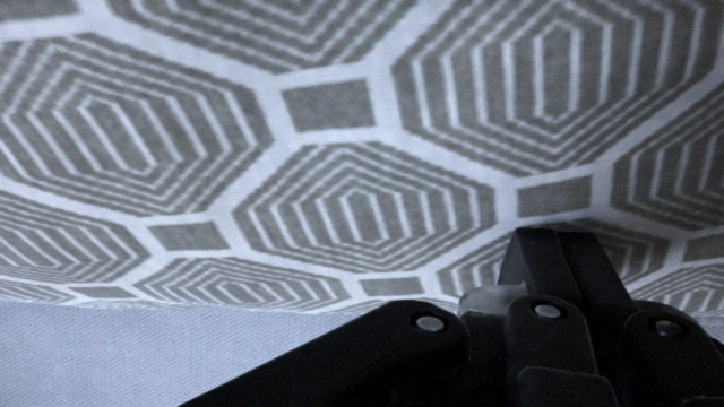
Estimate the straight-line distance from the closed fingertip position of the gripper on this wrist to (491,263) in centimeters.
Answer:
1.1

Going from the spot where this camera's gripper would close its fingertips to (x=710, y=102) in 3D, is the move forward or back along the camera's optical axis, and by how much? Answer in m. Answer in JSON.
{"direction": "back", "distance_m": 0.035}

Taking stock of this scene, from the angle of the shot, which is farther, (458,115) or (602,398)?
(458,115)

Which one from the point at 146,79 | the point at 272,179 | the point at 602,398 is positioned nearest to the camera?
the point at 602,398

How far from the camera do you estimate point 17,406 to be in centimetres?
33.2

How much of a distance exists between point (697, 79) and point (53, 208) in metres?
0.108

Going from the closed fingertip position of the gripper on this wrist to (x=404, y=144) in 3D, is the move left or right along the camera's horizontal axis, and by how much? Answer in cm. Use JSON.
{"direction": "left", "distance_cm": 3.0}

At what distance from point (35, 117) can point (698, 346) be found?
0.333ft

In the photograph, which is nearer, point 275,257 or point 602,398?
point 602,398

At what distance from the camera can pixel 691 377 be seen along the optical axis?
109 mm

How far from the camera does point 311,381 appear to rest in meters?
0.101

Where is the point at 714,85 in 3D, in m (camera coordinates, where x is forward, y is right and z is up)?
(0.129, 0.054, 0.018)

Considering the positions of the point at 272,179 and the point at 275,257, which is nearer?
the point at 272,179

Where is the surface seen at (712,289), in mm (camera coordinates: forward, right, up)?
(192, 79, -20)

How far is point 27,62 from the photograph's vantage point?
0.116m

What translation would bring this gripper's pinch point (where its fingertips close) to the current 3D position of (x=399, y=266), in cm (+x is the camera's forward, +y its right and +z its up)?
(0.2, -2.9, -0.1)

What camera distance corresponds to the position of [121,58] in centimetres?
11.5

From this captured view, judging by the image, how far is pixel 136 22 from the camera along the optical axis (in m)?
0.110

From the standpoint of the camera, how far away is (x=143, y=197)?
5.74 inches

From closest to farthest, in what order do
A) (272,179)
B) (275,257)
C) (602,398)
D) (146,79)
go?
(602,398)
(146,79)
(272,179)
(275,257)

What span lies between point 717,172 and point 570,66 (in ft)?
0.147

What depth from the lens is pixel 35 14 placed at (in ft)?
0.355

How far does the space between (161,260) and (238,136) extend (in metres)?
0.046

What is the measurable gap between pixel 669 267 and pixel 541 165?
5.6 cm

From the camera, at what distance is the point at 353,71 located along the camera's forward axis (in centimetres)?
12.1

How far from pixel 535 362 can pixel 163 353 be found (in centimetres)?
22.3

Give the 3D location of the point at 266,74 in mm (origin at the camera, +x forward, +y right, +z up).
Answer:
(121, -14, 18)
